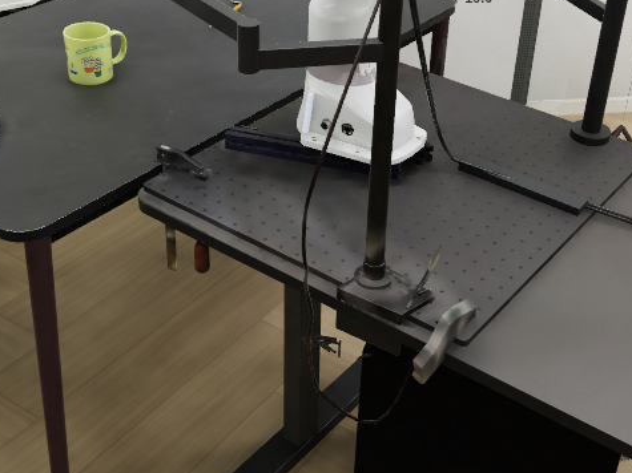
### What depth would a depth sensor at the camera report for the yellow green cup located at (87, 64)? Tell me briefly.
Looking through the camera, the yellow green cup located at (87, 64) is about 1.88 metres away.

### What depth would a depth sensor at the camera report for the spot at pixel (16, 360)? Tell me briefly.
In this image, the depth of the spot at pixel (16, 360) is roughly 2.39 metres.

### What's the camera depth reading for the spot at pixel (363, 150)? Tell me briefly.
The depth of the spot at pixel (363, 150) is 1.58 metres.

### What depth does the camera see the spot at pixel (442, 128) at? Tell me briefly.
Along the camera's viewing axis, the spot at pixel (442, 128) is 1.75 metres out.

### Quick one: depth of the spot at pixel (504, 229)? Tell me briefly.
The range from the camera to the spot at pixel (504, 229) is 1.49 metres.

### Is the spot at pixel (236, 351) nearer than 6 metres to the camera or not? Yes or no?
yes

### Is the spot at pixel (88, 246) nearer to the point the photo was taken from than the spot at pixel (16, 234)? Yes or no?
no

